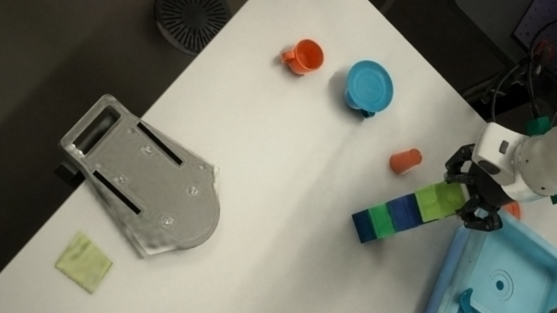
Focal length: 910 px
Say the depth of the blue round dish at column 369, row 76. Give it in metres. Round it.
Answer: 1.7 m
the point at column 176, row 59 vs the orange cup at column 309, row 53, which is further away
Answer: The point at column 176, row 59
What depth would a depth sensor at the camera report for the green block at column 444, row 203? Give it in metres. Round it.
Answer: 1.4 m
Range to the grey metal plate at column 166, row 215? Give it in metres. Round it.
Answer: 1.4 m
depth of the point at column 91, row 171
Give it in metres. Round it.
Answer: 1.4 m
